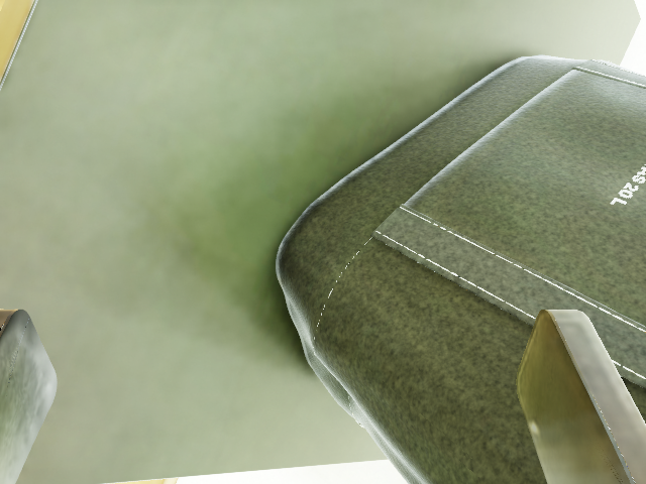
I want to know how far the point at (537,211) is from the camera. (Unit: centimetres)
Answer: ~30.7 cm.
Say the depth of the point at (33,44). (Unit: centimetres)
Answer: ~22.0 cm.
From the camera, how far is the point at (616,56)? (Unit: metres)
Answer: ~0.596 m.
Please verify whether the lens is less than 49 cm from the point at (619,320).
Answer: Yes.
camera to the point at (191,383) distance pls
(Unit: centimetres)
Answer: ~33.5 cm.
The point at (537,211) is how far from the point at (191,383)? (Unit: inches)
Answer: ~9.2 in.
